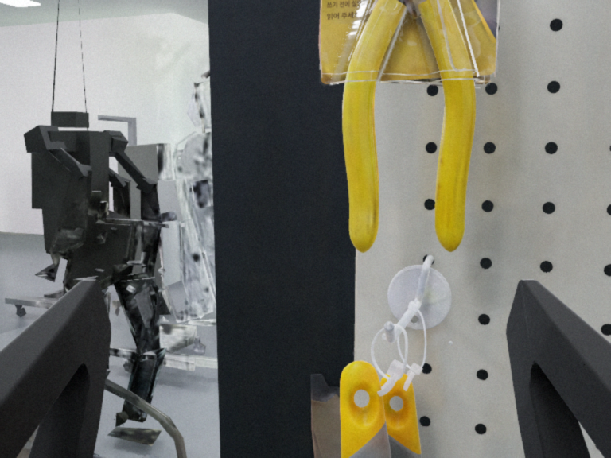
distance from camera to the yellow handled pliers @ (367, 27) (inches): 10.4
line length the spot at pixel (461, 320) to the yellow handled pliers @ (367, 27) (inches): 6.7
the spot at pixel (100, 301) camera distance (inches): 5.0
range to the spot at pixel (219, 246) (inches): 18.1
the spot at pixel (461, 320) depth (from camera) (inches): 14.4
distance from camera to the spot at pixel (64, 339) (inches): 4.3
